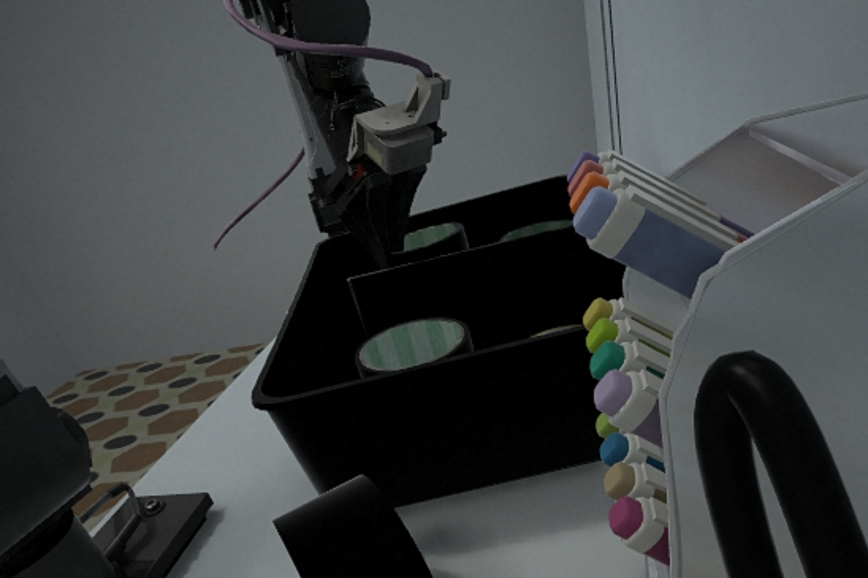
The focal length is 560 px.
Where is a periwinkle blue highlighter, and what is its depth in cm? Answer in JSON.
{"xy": [664, 255], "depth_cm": 12.5}
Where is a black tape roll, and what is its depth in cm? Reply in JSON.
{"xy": [384, 572], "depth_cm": 23.4}
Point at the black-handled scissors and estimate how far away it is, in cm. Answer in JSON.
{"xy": [832, 547], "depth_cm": 9.5}
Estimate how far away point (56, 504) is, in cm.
29.1
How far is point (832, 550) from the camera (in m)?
0.10
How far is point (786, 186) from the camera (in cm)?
17.4
